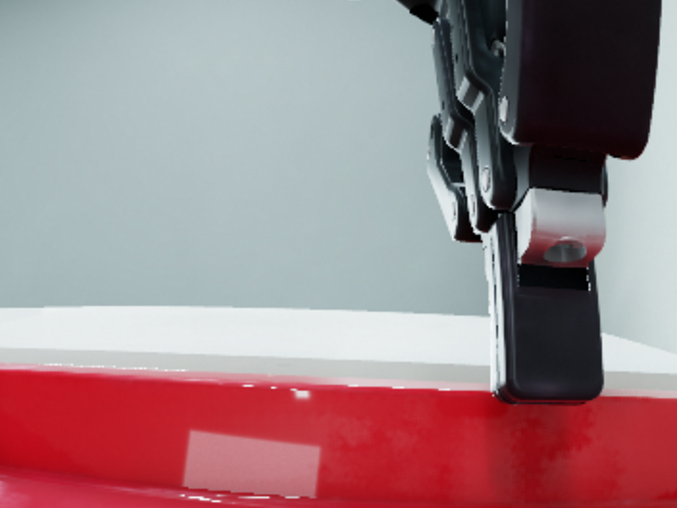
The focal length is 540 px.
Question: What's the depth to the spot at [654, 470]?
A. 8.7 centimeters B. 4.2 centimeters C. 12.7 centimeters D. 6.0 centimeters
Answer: C

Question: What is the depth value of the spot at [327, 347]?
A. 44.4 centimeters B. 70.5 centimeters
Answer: A

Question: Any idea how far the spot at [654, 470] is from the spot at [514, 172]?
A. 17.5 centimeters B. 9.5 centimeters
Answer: B

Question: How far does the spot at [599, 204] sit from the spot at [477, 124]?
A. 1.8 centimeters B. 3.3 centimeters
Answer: B

